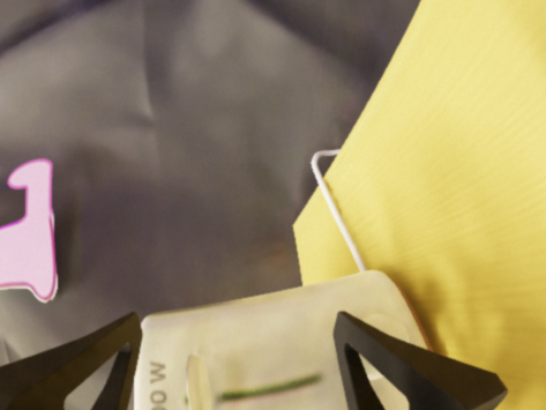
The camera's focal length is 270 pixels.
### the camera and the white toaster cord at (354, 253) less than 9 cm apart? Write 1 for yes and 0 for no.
0

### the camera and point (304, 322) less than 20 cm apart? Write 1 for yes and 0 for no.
1

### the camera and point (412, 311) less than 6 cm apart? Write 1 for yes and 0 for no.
0

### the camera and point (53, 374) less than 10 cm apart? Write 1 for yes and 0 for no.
1

